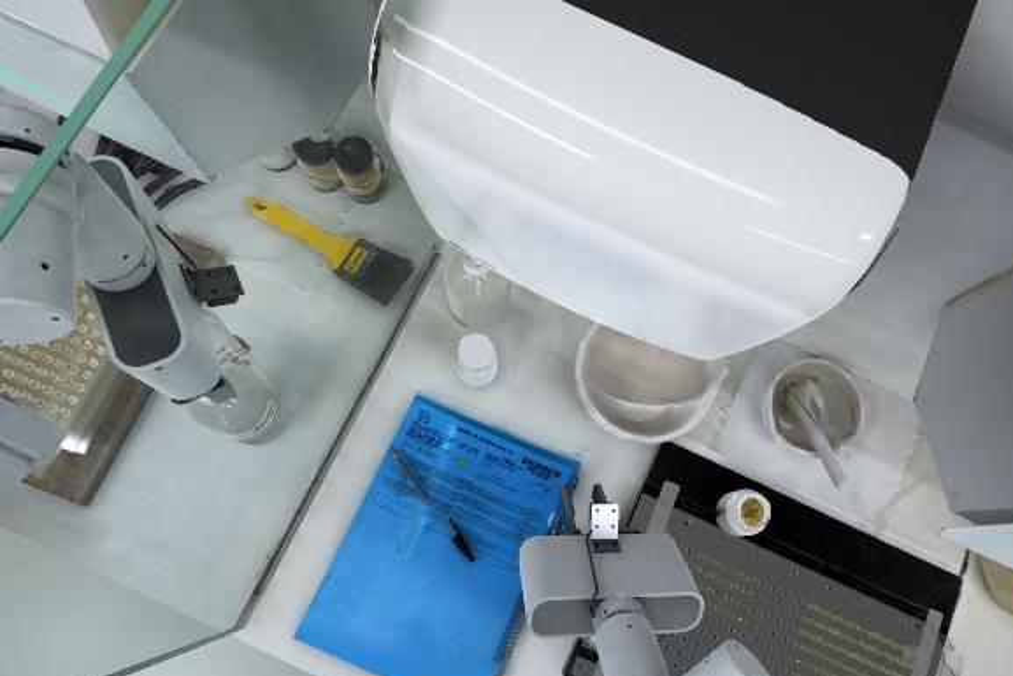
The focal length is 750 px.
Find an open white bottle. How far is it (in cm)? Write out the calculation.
Location: (727, 520)
Edge pixels: (716, 513), (770, 513)
Span in pixels = 770 - 716 = 54 px
Real span ~ 6.6 cm
Distance from the camera = focal length * real span / span in pixels = 750 * 6.6 / 54 = 91.7 cm
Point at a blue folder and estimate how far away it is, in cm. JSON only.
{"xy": [418, 604], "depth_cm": 87.2}
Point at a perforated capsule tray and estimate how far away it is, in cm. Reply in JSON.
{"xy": [775, 611], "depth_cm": 86.5}
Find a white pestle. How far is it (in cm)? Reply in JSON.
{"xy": [803, 409], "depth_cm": 93.2}
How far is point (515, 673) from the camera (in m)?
0.876
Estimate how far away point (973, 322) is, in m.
0.644
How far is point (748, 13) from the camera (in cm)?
39.6
